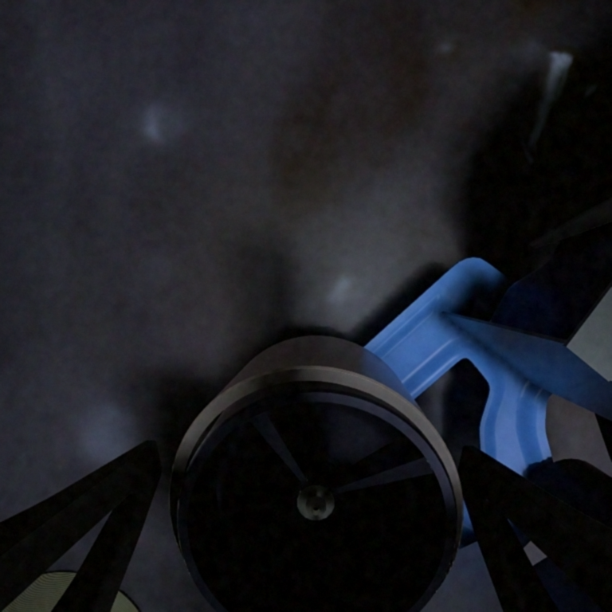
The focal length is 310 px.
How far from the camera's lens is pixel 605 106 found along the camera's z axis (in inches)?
6.17

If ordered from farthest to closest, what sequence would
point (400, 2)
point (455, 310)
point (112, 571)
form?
point (400, 2) → point (455, 310) → point (112, 571)

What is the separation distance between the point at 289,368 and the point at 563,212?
9.9cm

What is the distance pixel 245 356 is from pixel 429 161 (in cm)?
14.1

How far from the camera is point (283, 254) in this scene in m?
0.165

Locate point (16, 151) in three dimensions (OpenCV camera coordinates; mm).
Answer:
(-152, -81, 163)

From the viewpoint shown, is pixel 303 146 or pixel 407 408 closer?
pixel 407 408

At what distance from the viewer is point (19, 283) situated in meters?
0.168

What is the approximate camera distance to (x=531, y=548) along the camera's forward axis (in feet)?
0.576

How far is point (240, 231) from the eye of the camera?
6.46 inches

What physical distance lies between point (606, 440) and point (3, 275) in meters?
0.298

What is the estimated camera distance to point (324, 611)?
0.093 m

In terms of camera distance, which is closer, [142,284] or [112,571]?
[112,571]

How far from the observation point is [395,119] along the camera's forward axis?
159mm

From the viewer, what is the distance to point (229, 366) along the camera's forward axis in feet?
0.557

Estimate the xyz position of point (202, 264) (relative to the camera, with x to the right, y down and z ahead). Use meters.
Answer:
(-0.055, -0.022, 0.166)

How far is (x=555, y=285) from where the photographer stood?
0.307ft

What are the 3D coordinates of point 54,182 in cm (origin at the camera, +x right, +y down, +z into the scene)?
(-13.3, -6.5, 16.4)

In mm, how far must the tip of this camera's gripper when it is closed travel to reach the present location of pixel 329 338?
45

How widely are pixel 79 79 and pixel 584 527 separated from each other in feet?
0.833

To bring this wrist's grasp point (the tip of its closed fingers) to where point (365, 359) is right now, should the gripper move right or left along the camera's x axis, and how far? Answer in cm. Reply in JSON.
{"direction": "right", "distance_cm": 2.0}

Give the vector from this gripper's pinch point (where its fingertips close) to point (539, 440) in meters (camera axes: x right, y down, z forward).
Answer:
(0.099, 0.008, 0.031)

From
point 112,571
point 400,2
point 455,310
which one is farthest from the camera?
point 400,2

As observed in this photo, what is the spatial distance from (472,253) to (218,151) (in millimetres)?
143

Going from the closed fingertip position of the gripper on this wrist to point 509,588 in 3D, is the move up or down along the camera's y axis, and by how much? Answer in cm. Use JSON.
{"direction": "down", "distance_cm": 2.0}

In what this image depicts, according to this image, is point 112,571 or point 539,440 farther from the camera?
point 539,440
